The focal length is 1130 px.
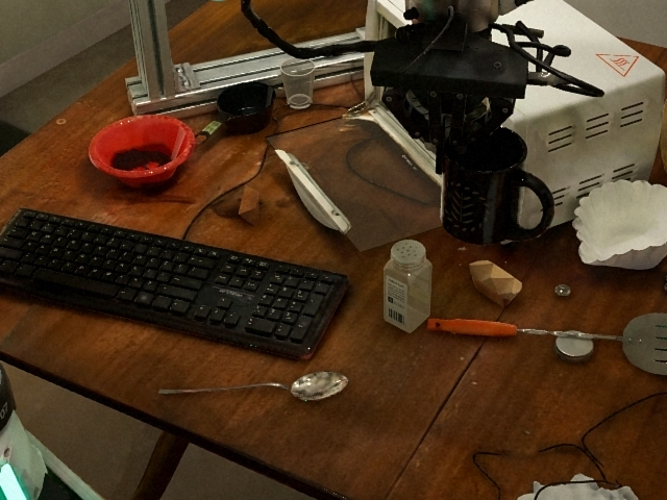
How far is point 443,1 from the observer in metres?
0.98

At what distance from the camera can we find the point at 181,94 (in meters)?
1.67

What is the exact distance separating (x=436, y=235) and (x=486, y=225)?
1.061 ft

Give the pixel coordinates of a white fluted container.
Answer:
(617, 234)

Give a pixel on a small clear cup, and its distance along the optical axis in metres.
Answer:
(298, 88), 1.673 metres

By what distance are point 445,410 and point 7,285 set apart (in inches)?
22.25

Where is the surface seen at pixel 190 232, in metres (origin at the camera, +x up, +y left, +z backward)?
(0.023, 0.188, -1.486)

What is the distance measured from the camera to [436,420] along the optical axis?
122.6 cm

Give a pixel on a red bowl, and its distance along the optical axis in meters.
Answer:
[124,150], 1.604 meters

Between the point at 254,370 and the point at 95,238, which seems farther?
the point at 95,238

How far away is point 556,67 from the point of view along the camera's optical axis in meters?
1.39

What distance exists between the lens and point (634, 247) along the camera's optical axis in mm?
1431

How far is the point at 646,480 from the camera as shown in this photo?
115.5cm

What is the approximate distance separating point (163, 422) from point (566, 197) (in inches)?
22.23

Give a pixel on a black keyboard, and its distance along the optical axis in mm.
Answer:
[168, 272], 1399 mm

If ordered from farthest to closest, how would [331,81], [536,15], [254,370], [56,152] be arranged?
[331,81] > [56,152] > [536,15] > [254,370]

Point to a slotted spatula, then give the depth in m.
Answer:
(635,334), 1.280 m

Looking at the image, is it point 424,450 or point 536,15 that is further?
point 536,15

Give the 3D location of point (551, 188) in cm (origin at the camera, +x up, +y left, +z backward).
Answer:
(7.6, -26.6, -138.3)

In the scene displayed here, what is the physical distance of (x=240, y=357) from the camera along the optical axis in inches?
51.48

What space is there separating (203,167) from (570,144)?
1.723 ft

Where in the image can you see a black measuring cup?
(255, 106)

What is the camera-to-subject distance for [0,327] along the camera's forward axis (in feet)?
4.46
